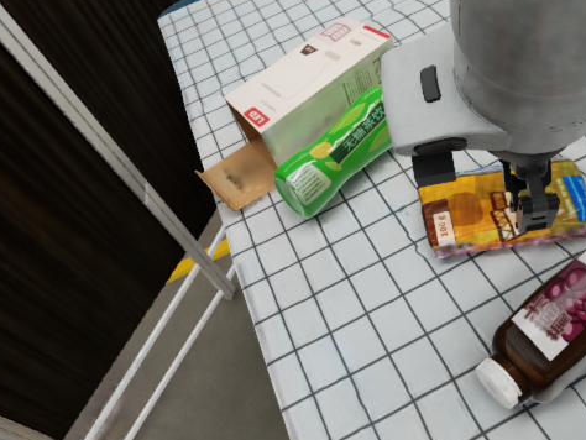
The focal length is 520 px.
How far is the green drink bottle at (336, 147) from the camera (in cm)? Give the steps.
Physical span ≈ 5.8 cm
Edge pixels: (324, 133), (357, 171)
Apparent span = √((357 - 324)² + (171 - 133)²) = 50 px
Distance = focal length · physical span / apparent span = 520 · 5.8 / 50 = 60.3 cm
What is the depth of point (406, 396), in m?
0.440
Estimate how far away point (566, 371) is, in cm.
38.4
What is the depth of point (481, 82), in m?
0.249
